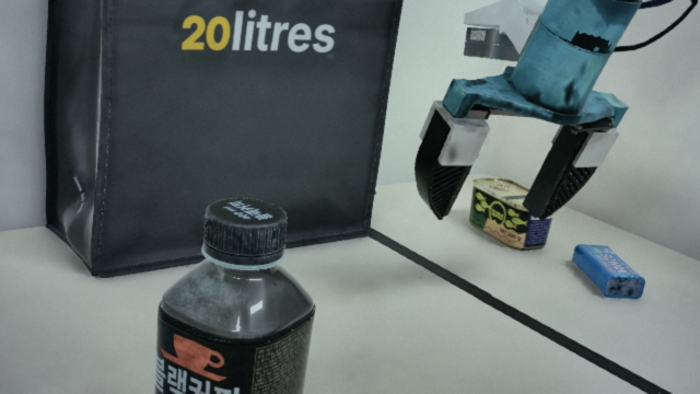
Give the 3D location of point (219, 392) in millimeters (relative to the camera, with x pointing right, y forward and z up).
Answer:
(-60, 368, -90)

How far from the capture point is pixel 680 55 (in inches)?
34.50

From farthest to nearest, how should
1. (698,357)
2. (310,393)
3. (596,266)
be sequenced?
1. (596,266)
2. (698,357)
3. (310,393)

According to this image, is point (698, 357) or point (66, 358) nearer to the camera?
point (66, 358)

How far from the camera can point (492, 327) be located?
664mm

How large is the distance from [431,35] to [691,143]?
32.5 centimetres

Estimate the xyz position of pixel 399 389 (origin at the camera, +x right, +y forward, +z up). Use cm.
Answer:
(3.5, 55.6, -13.4)

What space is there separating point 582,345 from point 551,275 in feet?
0.475

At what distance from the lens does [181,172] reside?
2.246 ft

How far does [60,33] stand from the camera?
686 mm

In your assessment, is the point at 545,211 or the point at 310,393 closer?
the point at 310,393

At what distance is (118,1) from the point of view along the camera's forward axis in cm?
60.0

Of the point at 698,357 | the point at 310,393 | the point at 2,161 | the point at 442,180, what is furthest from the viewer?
the point at 2,161

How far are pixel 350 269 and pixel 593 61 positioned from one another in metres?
0.300

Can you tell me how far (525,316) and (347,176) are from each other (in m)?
0.224

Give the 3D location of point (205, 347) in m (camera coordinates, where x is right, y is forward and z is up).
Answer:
(-0.066, 0.364, -0.068)

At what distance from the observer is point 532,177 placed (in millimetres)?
1055

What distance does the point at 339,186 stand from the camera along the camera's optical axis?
0.794 meters

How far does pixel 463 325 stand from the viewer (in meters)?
0.661

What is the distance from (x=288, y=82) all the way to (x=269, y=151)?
65 millimetres

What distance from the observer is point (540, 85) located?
1.869 ft

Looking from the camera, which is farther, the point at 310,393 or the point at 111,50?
the point at 111,50

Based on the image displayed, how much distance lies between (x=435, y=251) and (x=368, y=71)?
0.641ft
